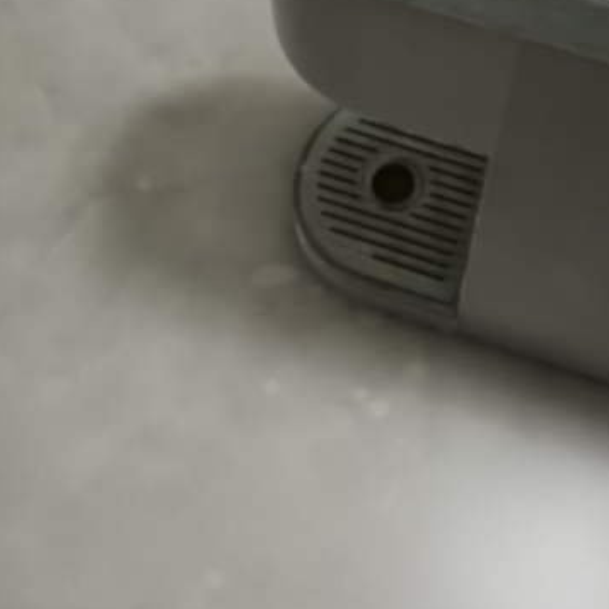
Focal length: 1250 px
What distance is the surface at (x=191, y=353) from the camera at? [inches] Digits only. 24.1
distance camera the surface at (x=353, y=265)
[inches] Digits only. 23.3
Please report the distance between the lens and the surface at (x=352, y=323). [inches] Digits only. 24.2
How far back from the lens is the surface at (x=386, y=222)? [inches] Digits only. 23.6
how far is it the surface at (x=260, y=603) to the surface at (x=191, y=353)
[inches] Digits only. 4.8
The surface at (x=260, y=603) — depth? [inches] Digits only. 22.6
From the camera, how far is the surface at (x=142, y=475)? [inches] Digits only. 23.4
